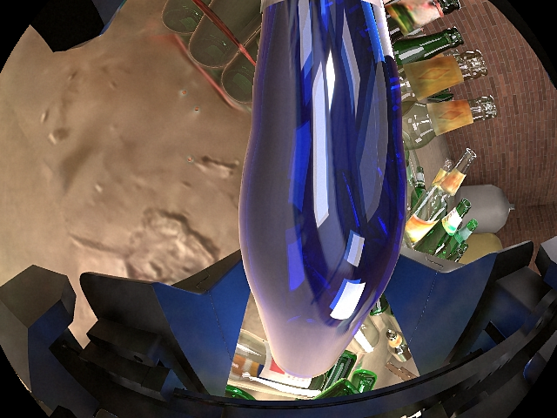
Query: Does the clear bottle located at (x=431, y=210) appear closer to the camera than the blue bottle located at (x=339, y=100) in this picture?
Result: no
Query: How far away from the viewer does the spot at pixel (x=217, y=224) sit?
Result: 0.217 m
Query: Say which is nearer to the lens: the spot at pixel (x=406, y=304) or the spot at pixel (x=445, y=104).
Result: the spot at pixel (x=406, y=304)
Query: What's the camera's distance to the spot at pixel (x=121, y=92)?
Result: 0.153 m
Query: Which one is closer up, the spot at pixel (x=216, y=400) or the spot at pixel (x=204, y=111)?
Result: the spot at pixel (x=216, y=400)
